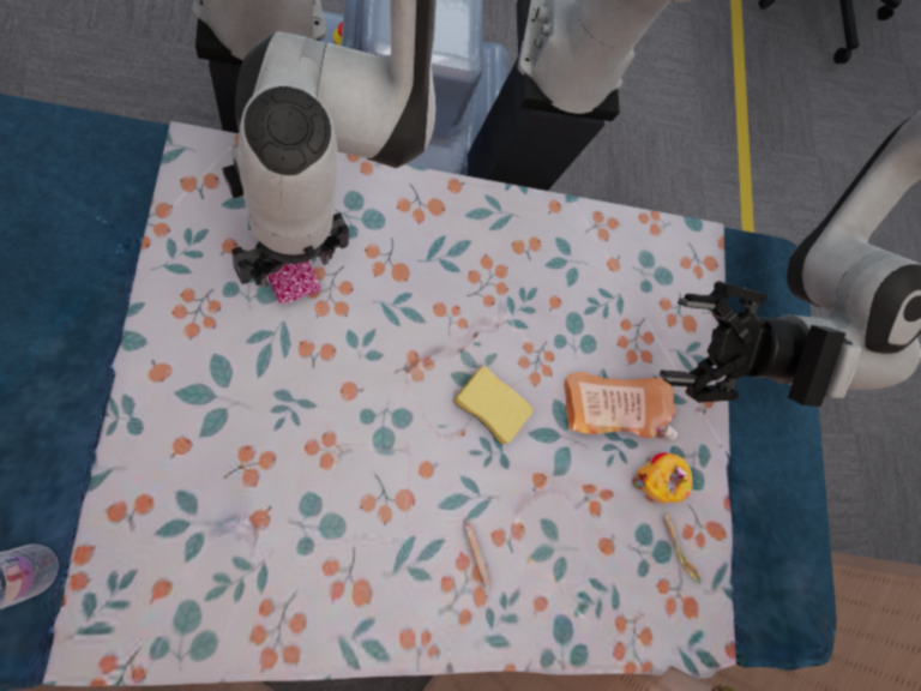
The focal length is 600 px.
How far should the jaws open to grab the orange pouch at pixel 639,404? Roughly is fine. 8 cm, roughly.
